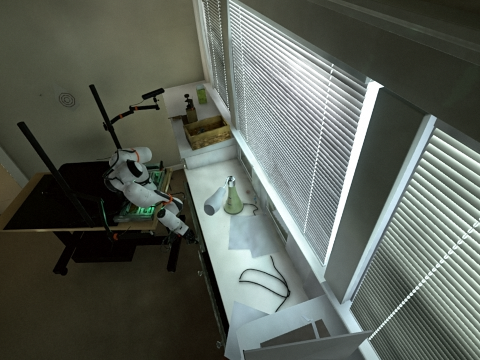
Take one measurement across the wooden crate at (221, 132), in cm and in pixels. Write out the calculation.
Actual size ≈ 34.0 cm
Edge pixels: (186, 138), (229, 125)
Size in the image = √((229 − 186)² + (138 − 125)²) = 45 px
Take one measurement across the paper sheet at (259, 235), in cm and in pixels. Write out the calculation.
Actual size ≈ 16.8 cm
Edge pixels: (247, 239), (272, 231)
Size in the image = √((272 − 247)² + (239 − 231)²) = 26 px
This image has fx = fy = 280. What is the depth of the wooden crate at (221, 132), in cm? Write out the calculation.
Distance from the camera = focal length × actual size / size in the image = 280 × 34.0 / 45 = 211.6 cm
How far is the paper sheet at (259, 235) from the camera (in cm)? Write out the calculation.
Distance from the camera = focal length × actual size / size in the image = 280 × 16.8 / 26 = 180.9 cm
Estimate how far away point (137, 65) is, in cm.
264.1
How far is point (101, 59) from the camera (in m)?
2.515
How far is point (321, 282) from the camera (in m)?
1.170
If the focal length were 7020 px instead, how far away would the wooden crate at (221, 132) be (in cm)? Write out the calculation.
Distance from the camera = focal length × actual size / size in the image = 7020 × 34.0 / 45 = 5304.0 cm
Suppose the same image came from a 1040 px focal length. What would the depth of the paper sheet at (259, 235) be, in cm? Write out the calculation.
Distance from the camera = focal length × actual size / size in the image = 1040 × 16.8 / 26 = 672.0 cm
